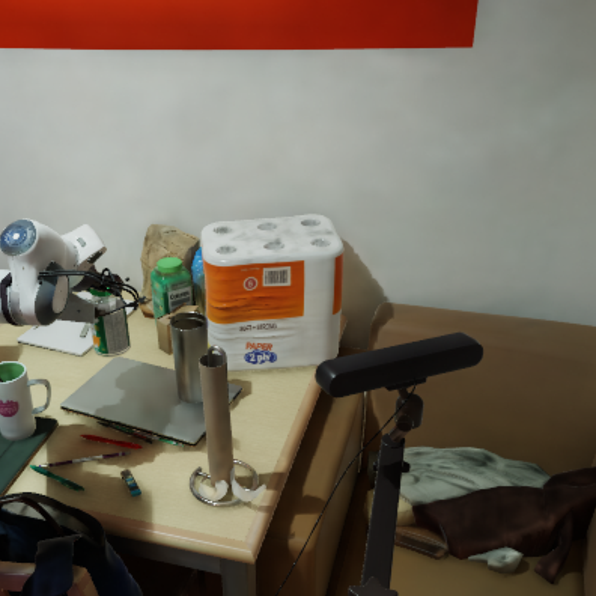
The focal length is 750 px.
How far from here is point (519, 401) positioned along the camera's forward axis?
1.817 m

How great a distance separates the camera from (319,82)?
178.9 centimetres

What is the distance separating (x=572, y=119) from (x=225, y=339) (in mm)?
900

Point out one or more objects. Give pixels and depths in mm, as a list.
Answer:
- grey laptop [124, 401]: 1639 mm
- paper towel pack [259, 276]: 1682 mm
- cardboard tube [214, 441]: 1350 mm
- dark brown cloth [483, 510]: 1667 mm
- white mug [17, 419]: 1495 mm

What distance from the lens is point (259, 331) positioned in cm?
174.7

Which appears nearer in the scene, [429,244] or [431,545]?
[431,545]

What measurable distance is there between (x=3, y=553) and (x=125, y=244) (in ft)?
3.454

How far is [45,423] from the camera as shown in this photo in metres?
1.577

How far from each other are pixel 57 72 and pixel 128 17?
0.824 ft

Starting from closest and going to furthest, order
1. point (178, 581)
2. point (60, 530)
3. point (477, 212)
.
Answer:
point (60, 530)
point (178, 581)
point (477, 212)

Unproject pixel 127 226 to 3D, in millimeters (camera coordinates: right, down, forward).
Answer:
(-476, -198, 2080)

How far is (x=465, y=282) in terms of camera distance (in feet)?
6.328

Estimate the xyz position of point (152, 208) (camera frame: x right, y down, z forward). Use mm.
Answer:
(-394, -242, 2036)

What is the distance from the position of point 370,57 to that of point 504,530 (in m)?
1.090

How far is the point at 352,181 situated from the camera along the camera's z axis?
6.159 feet

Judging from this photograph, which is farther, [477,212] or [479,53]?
[477,212]

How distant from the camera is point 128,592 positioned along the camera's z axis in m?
1.285

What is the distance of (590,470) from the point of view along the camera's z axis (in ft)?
5.687
